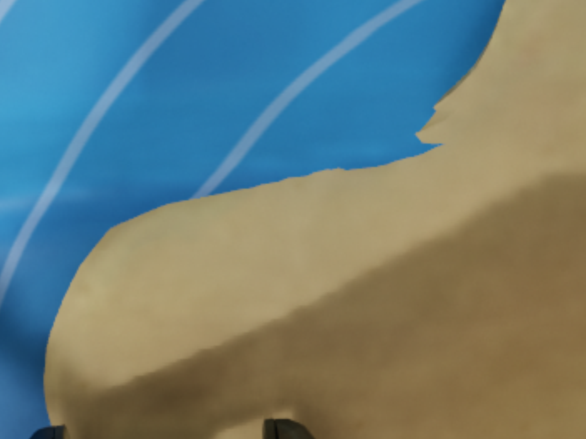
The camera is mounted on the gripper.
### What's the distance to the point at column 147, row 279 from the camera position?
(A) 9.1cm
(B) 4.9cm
A

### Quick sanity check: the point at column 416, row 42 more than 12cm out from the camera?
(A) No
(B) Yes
A

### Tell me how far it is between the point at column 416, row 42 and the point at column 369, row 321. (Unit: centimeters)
3.0cm

